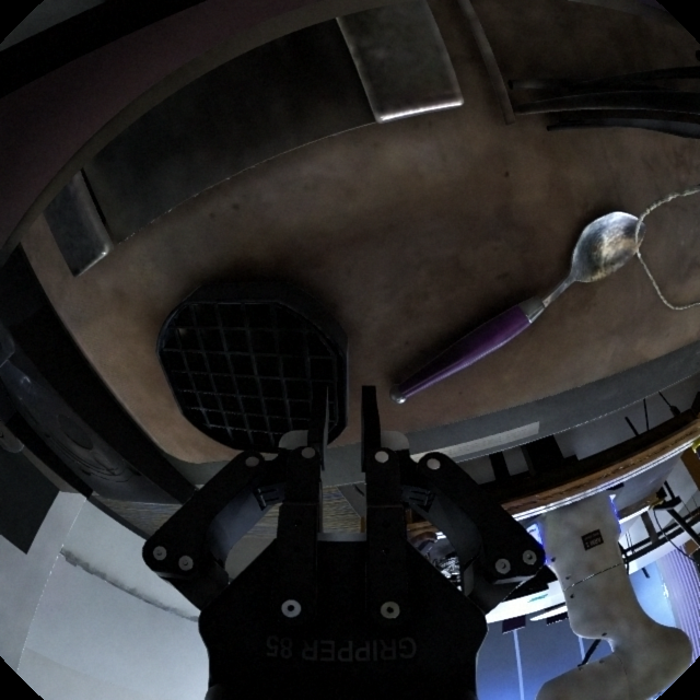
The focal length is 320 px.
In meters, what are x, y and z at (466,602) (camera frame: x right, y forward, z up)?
(0.033, 0.067, -0.072)

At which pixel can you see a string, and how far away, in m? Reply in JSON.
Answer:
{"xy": [656, 202], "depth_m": 0.064}

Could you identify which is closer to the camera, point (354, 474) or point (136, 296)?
point (136, 296)

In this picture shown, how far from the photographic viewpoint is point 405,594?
0.220ft

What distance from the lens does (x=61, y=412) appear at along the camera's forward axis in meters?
0.225

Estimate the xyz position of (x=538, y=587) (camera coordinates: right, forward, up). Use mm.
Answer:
(525, 608, -663)

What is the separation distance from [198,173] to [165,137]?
0.083ft

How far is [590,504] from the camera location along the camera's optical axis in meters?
0.366

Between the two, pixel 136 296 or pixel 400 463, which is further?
pixel 136 296

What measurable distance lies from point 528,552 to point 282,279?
151mm

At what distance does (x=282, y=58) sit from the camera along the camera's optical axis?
0.086 meters

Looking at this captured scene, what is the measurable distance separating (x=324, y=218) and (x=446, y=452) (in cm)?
18.2

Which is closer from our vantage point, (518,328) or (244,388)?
(518,328)

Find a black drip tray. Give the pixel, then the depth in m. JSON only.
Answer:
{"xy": [312, 304], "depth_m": 0.143}

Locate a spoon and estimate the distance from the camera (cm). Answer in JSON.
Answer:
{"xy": [514, 319], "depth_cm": 14.2}

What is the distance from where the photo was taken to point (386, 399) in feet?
0.622

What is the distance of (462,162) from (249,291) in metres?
0.109

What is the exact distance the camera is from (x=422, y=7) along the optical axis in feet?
0.213

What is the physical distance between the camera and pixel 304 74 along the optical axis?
9.1 cm

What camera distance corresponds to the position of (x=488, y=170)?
114 millimetres
